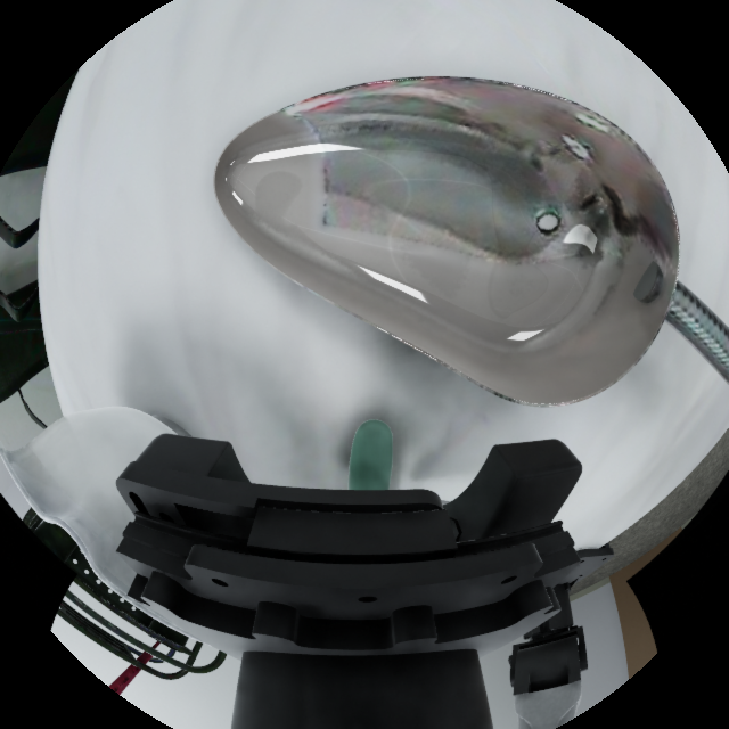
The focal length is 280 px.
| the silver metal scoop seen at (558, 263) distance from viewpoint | 3.8 inches |
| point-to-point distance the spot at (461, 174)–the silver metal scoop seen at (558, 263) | 2.1 inches |
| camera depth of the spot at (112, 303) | 5.9 inches |
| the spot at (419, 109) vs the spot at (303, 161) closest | the spot at (419, 109) |
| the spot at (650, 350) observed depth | 3.9 inches |
